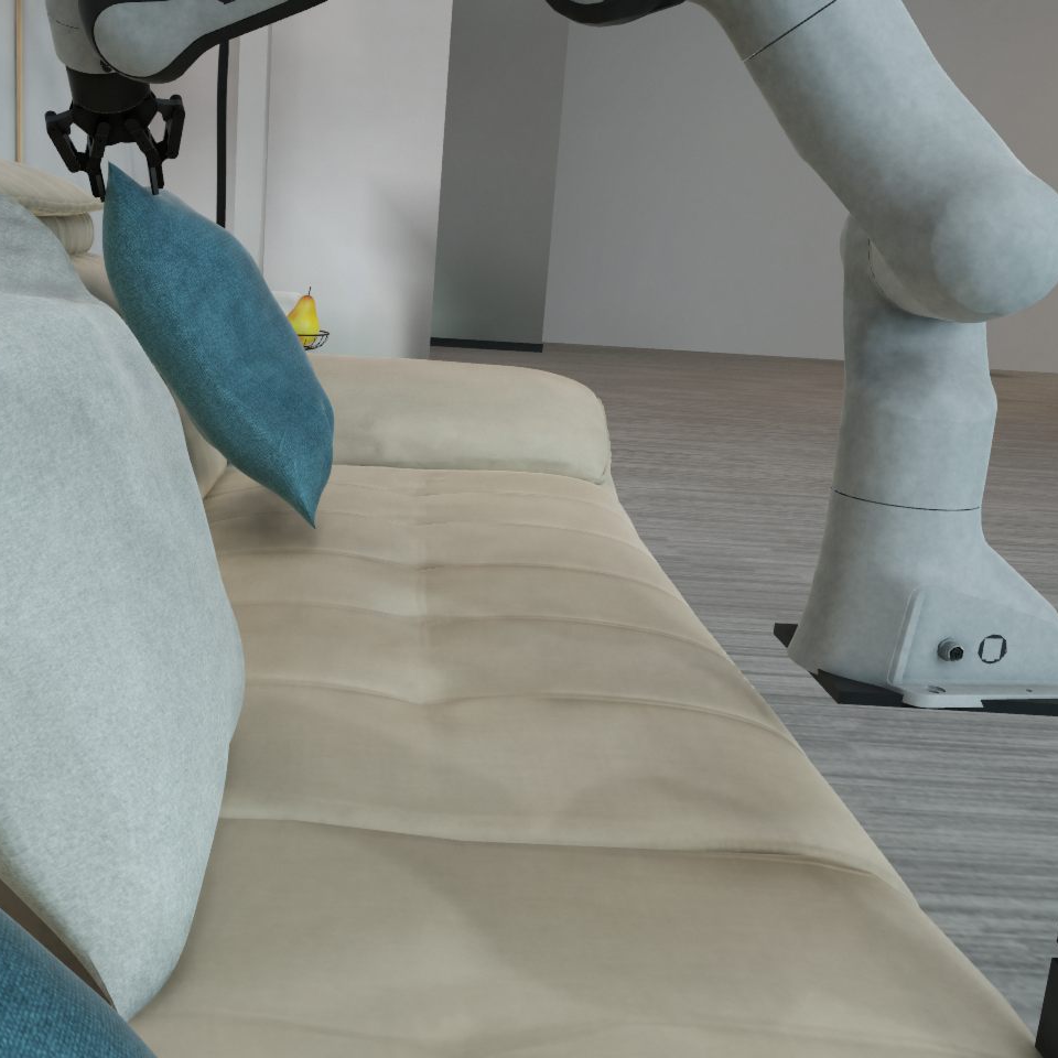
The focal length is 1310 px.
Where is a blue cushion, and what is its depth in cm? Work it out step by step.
Position in the image: (266, 430)
Opposite edges: (108, 163), (320, 495)
Span in the image = √((320 - 108)² + (495 - 163)²) = 394 px
Physical span ≈ 40.0 cm
Distance = focal length × physical span / span in the image = 1310 × 40.0 / 394 = 133.0 cm
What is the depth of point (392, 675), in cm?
105.2
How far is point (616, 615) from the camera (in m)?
1.238
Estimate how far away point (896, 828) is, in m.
1.755
